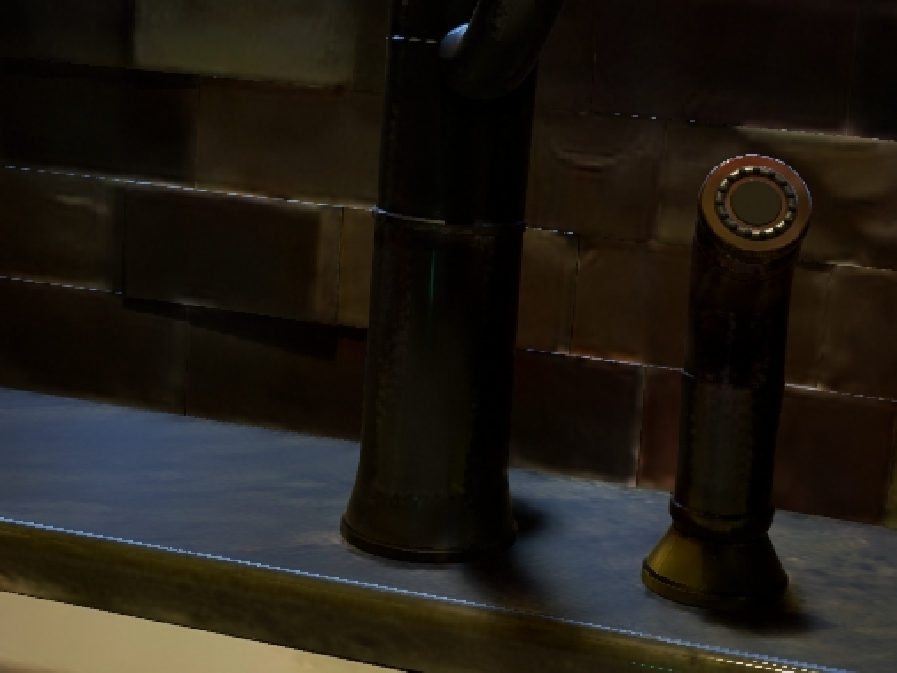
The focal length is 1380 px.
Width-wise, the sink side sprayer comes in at 1.2 inches.
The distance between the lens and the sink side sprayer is 16.7 inches.
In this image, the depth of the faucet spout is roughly 15.3 inches.
